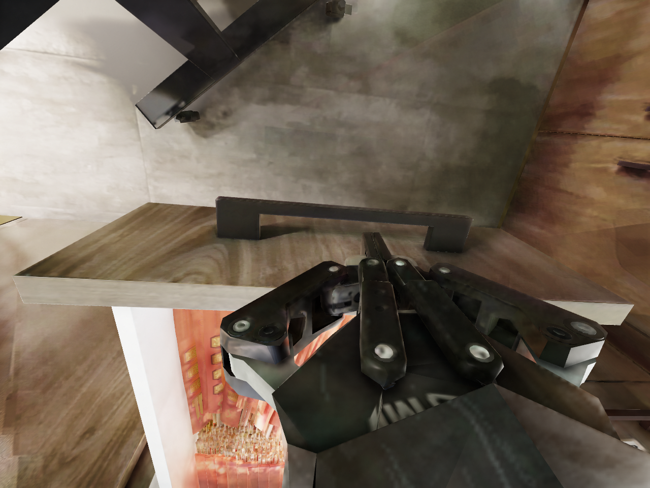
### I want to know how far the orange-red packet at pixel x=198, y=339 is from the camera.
0.304 meters

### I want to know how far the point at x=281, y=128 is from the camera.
0.883 meters

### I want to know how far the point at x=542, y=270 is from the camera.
0.237 meters

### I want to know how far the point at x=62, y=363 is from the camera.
0.405 meters

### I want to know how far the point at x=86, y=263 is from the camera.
0.177 meters

